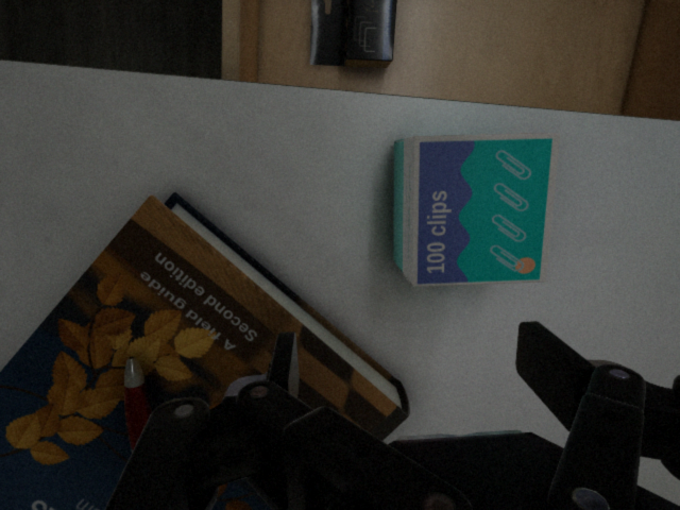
Q: Depth of point 165,36 from the viewer?
A: ~100.8 cm
Q: Give me the depth of point 199,162.
A: ~24.3 cm
Q: How far does point 507,49 sit from point 165,36?
A: ~93.0 cm
Q: Report the depth difference of point 507,49 with respect to point 24,269.
A: ~12.7 cm
